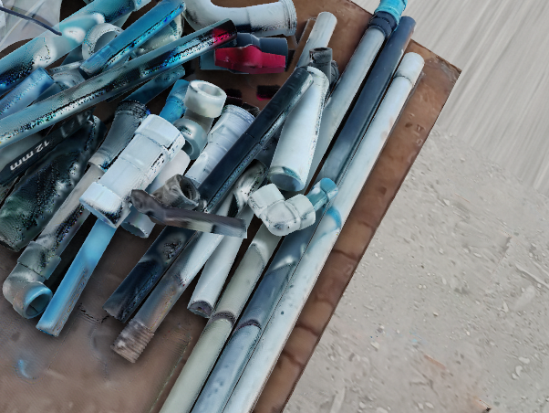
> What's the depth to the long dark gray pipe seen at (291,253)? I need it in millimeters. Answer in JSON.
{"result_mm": 550}
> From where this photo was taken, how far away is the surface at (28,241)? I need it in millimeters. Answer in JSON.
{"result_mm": 507}
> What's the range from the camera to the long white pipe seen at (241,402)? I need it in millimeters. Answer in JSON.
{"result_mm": 495}
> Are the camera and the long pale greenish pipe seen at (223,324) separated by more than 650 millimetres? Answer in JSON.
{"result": false}
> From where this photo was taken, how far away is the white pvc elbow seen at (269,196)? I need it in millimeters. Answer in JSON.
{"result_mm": 531}
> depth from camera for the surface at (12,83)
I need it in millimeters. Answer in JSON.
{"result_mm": 536}
